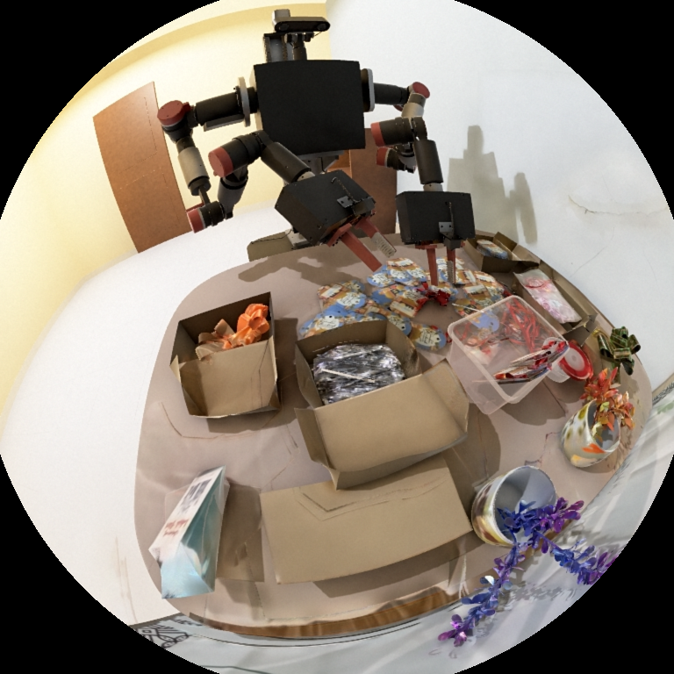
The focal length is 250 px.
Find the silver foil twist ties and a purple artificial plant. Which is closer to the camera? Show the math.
Silver foil twist ties: pixel (333, 387), depth ~ 35.0 cm
Purple artificial plant: pixel (534, 522), depth ~ 13.2 cm
Depths: 13.2 < 35.0
Answer: purple artificial plant
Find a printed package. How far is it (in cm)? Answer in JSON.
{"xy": [194, 510], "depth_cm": 18.5}
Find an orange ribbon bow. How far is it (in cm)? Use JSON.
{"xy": [215, 341], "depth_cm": 38.7}
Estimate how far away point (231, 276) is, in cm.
61.8
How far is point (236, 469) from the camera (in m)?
0.275
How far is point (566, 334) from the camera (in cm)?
37.5
